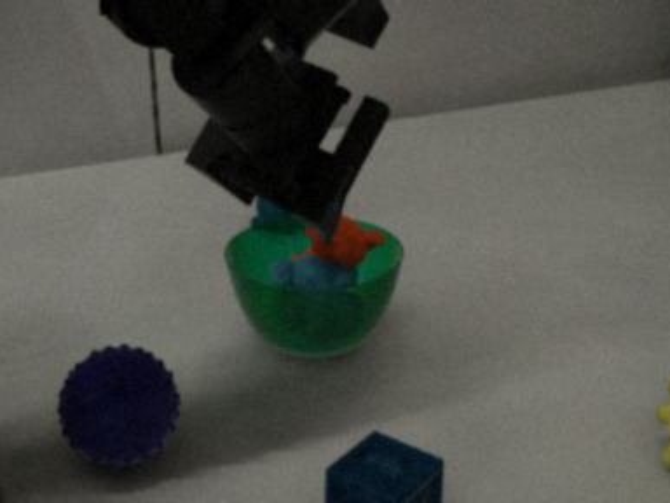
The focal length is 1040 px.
How much further away from here is the spot at pixel column 166, row 144 than the purple ball seen at column 121, row 425 (m)? Number only.
=> 0.7
Could you check which is nearer to the camera, the spot at pixel column 632, row 142 or the spot at pixel column 632, row 18?
=> spot at pixel column 632, row 142
Which is nearest the camera out of the spot at pixel column 203, row 42 and the spot at pixel column 618, row 7?
=> spot at pixel column 203, row 42
Estimate how far from the lens the spot at pixel column 510, row 135 is. Use m. Number only.
=> 1.4
Tell me the distance from the camera to the spot at pixel column 369, row 444. Use m. Number only.
=> 0.7
Distance between the spot at pixel column 510, row 135 and the spot at pixel column 203, row 42 please
Use m. Number only.
=> 0.9
Give me the direct distance from the spot at pixel column 618, row 7 to the purple ball seen at column 121, row 425. Use m. Number only.
=> 1.2
